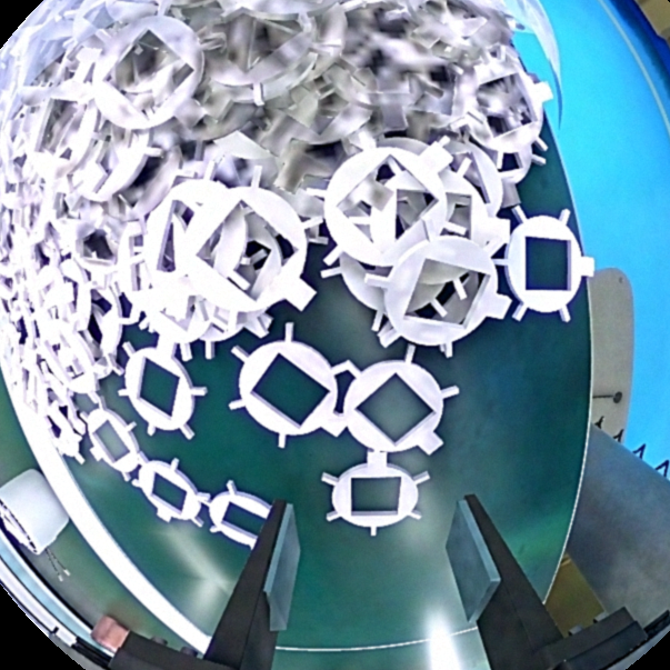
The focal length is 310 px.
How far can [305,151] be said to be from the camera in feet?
0.286

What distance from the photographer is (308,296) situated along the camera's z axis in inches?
3.80

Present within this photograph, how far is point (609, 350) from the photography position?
0.446 metres

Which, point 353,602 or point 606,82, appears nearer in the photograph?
point 353,602

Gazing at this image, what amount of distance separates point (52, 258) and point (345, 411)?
0.149 meters

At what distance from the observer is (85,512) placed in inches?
6.05

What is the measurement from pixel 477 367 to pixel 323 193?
84mm

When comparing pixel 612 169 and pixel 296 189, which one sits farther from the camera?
pixel 612 169

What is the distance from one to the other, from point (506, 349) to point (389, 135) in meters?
0.091

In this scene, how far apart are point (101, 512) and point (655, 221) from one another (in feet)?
5.589

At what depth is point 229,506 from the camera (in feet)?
0.433

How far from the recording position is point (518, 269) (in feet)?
0.316

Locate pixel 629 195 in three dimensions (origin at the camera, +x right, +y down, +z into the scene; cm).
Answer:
(114.5, -53.1, 70.1)

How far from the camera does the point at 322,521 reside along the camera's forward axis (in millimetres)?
129

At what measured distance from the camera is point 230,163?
86mm

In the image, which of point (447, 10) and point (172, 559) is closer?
point (447, 10)

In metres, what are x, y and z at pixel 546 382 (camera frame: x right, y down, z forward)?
(0.089, 0.022, 0.108)
